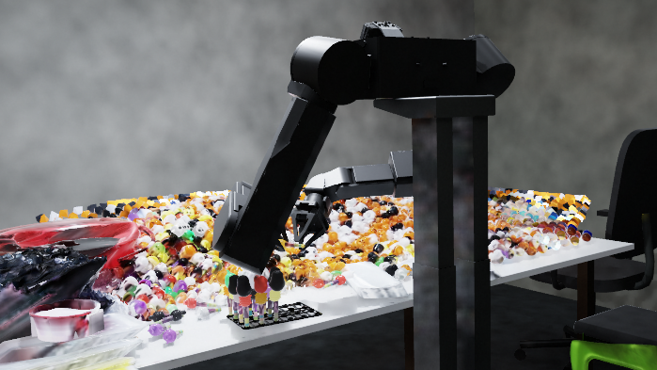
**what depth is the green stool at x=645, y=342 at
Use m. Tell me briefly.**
That's 1.82 meters.

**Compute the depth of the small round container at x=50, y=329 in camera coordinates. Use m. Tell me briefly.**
Approximately 1.34 meters.

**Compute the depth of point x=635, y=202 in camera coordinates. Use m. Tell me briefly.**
About 2.87 meters from the camera.

